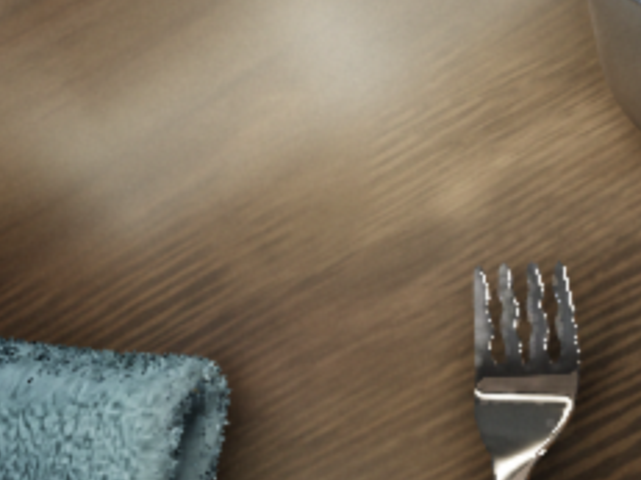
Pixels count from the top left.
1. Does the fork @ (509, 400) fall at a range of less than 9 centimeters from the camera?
no
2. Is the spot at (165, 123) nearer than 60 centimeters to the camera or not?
yes
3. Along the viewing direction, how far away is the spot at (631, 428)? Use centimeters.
15.6
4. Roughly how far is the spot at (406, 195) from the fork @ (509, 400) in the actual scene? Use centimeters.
6.7
